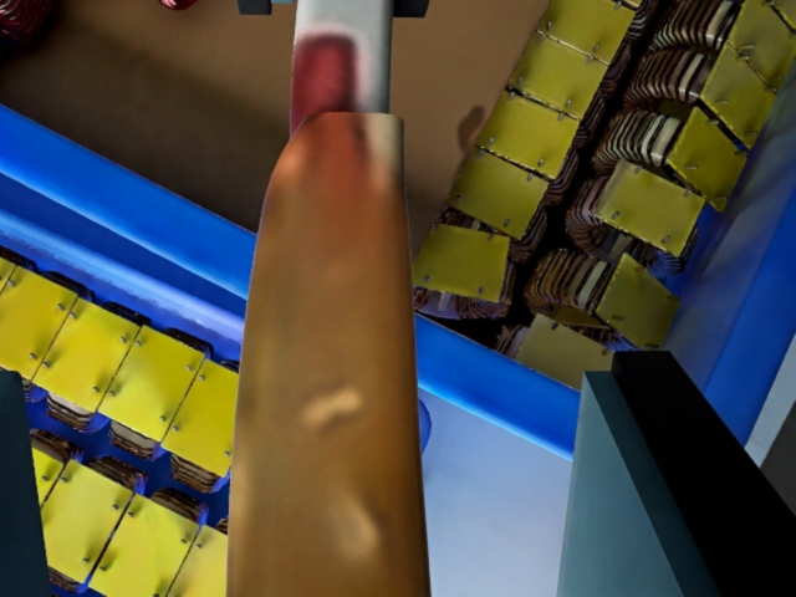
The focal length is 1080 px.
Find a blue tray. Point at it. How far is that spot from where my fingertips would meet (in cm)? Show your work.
Where the fingertips would meet: at (300, 523), depth ≈ 8.6 cm
Blue tray: at (182, 228), depth ≈ 24.1 cm
Forward = object depth - fingertip depth = 24.1 - 8.6 = 15.5 cm
Right of the fingertips ≈ -2.9 cm
Down from the fingertips ≈ -3.3 cm
Distance = sqrt(forward^2 + right^2 + down^2) = sqrt(15.5^2 + (-2.9)^2 + (-3.3)^2) = 16.1 cm
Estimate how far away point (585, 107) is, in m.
0.290
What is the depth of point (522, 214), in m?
0.283
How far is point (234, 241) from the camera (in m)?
0.241
